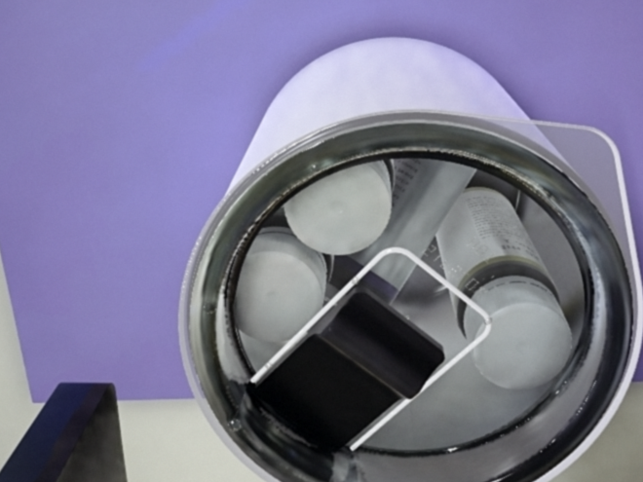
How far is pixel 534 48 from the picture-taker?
0.227 m

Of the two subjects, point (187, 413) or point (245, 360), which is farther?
point (187, 413)

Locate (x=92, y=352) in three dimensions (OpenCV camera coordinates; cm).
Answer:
(-7.6, 3.7, 26.9)

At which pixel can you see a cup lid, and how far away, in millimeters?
(421, 388), 158 millimeters

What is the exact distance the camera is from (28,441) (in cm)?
10.2

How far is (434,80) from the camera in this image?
165 millimetres

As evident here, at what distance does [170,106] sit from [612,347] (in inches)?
5.77

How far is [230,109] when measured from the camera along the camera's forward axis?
238mm

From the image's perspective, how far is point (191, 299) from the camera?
0.483 ft

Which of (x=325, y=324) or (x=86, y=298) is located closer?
(x=325, y=324)

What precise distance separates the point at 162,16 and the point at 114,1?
0.54 inches

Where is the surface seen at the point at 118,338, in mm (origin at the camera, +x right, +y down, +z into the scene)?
(-67, 32, 267)

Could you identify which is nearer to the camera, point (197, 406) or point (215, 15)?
point (215, 15)

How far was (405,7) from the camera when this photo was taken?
22.5 centimetres

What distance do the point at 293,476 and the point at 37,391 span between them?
146 millimetres

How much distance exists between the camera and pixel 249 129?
0.240m

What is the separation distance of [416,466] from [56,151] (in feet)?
0.477

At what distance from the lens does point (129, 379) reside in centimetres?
27.3
